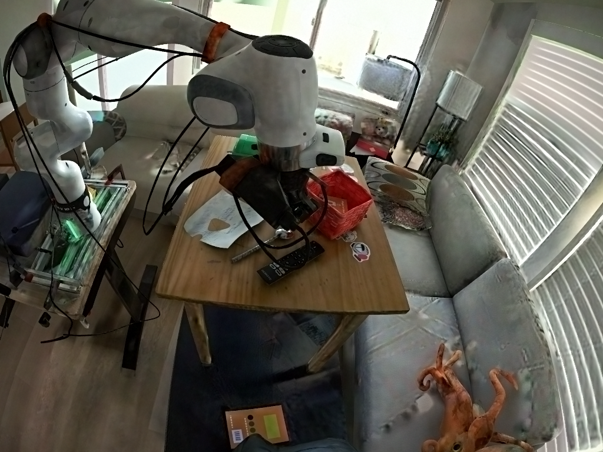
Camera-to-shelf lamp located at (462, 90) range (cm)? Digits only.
153.0
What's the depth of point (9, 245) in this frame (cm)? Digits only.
51.7
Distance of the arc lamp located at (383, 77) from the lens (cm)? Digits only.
149.2
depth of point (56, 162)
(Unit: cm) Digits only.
48.5
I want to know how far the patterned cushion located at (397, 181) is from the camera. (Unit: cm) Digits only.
161.2
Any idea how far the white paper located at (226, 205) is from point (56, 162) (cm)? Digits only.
51.5
